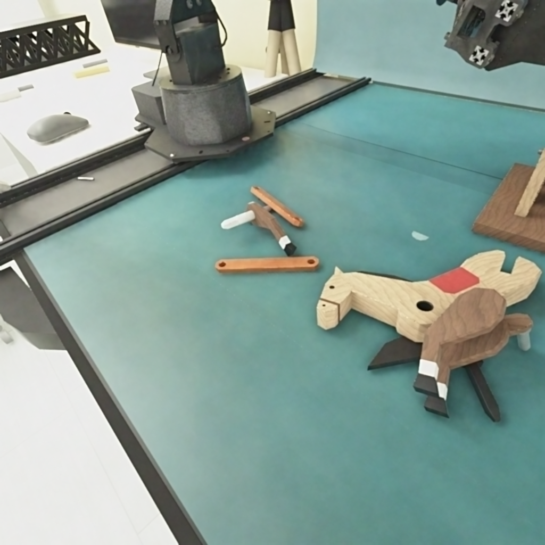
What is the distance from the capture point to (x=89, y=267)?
1.247 ft

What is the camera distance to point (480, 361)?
245mm

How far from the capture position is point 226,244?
384 mm

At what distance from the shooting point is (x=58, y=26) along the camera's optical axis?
3.972 ft

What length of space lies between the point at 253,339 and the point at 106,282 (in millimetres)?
178

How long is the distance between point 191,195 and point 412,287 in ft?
1.043

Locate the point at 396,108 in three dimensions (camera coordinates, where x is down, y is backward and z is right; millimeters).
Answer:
(-293, -616, 223)

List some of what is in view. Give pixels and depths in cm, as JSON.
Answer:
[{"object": "foreleg", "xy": [269, 220], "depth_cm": 35.8}, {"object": "computer mouse", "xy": [56, 123], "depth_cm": 67.8}, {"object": "hind legs", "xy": [467, 337], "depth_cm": 21.8}, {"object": "link", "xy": [269, 262], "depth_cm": 34.5}, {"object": "horse", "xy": [397, 302], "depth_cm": 26.8}]

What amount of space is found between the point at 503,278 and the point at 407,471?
169 millimetres

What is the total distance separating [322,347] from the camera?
10.82 inches

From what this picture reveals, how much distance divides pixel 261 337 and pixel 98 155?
0.469 metres

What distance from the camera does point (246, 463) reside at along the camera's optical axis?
0.719 ft

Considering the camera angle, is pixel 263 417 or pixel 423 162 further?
pixel 423 162

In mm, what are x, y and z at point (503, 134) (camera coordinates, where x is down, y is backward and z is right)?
(-203, -504, 339)

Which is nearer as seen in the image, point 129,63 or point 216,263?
point 216,263

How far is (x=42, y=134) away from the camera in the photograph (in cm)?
66.4

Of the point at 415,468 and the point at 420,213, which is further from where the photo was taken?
the point at 420,213

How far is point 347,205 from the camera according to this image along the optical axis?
0.414m
